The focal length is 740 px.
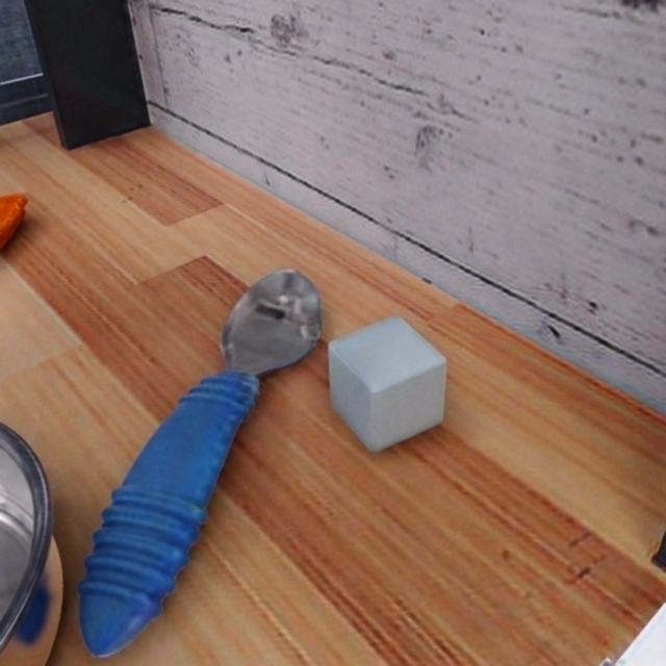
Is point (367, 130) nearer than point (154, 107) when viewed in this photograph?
Yes

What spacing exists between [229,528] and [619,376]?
121mm

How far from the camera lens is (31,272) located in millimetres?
288

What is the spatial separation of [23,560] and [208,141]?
23.2 centimetres

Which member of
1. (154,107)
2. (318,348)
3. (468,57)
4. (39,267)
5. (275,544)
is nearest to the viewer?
(275,544)

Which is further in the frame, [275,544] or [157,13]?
[157,13]

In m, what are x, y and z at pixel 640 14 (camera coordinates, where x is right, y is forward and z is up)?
(0.070, 0.169, 0.073)

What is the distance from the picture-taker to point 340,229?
30.2 centimetres

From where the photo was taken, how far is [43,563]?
0.147 m

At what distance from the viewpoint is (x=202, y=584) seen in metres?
0.175

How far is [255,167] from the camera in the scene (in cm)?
33.5

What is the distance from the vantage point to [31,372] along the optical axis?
0.788ft

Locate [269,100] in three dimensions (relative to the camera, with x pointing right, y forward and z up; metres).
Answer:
(-0.026, 0.303, 0.095)

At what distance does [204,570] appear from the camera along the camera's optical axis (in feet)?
0.584

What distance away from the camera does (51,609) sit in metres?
0.158

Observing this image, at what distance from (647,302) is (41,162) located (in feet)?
0.970

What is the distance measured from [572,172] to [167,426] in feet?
0.421
